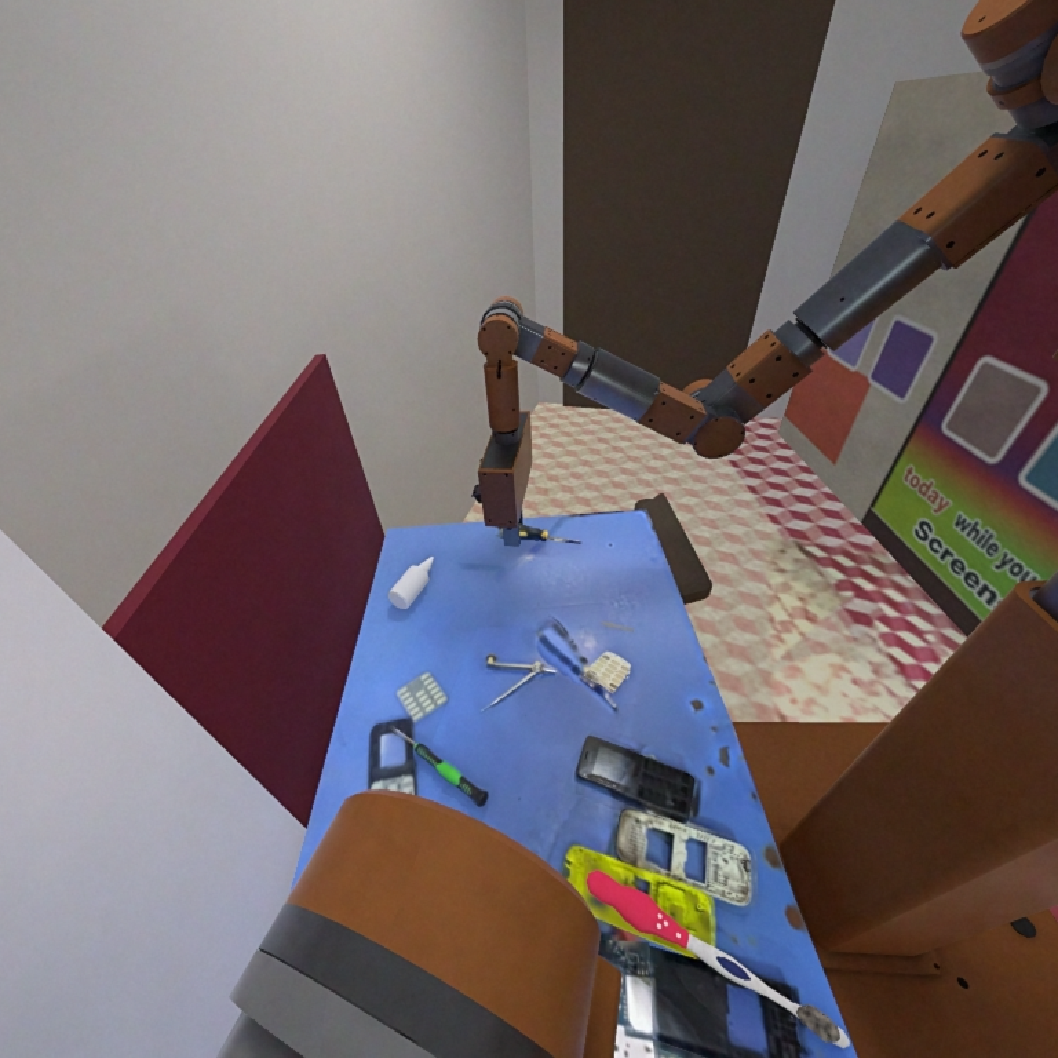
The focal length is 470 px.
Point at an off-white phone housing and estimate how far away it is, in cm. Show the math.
Pixel: (655, 846)
Edge pixels: (677, 881), (694, 829)
Size in pixels = sqrt((694 - 677)**2 + (881 - 829)**2) = 55 px
Physical size ~ 4.4 cm
Depth = focal length * physical size / size in pixels = 470 * 4.4 / 55 = 37.6 cm
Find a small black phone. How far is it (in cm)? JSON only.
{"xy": [649, 780], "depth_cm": 43.9}
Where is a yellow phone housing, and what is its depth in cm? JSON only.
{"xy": [666, 890], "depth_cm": 38.1}
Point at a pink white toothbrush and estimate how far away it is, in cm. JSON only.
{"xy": [655, 923], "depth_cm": 35.7}
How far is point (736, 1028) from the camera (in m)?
0.320
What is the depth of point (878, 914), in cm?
55.0
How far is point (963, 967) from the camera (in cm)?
65.4
